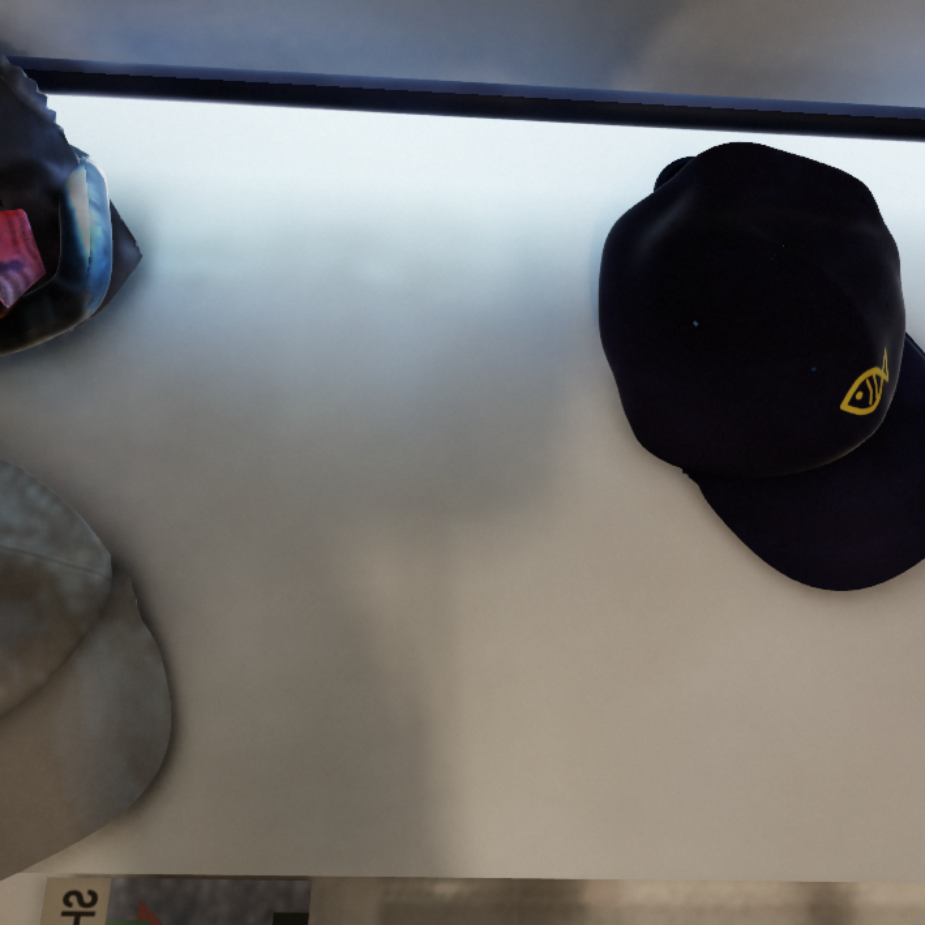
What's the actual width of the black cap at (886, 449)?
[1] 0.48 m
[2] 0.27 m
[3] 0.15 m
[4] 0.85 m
[3]
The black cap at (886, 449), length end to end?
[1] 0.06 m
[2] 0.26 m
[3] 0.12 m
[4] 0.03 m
[2]
